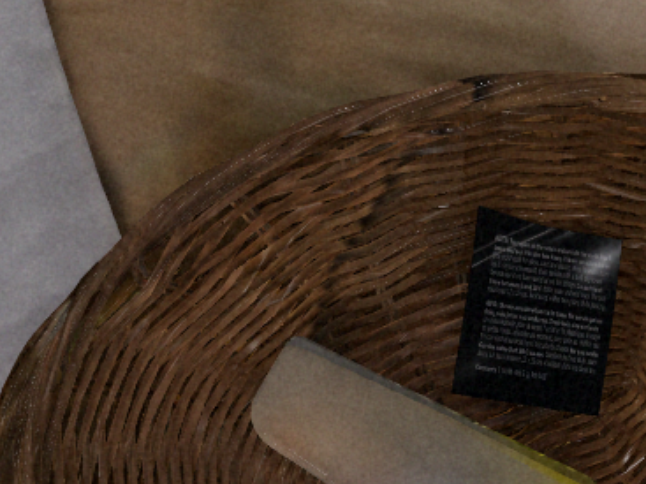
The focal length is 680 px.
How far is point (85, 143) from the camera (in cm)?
17.9
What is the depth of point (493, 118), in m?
0.139
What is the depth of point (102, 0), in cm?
17.4
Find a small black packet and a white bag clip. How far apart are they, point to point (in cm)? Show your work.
Small black packet: pixel (528, 301), depth ≈ 17.2 cm
White bag clip: pixel (403, 444), depth ≈ 15.8 cm
Difference across the image ≈ 4.7 cm
Depth difference = 17.2 − 15.8 = 1.4 cm
Distance = √(difference across the image² + depth difference²) = √(4.7² + 1.4²) = 4.9 cm
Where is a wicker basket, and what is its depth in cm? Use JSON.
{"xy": [631, 361], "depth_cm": 18.4}
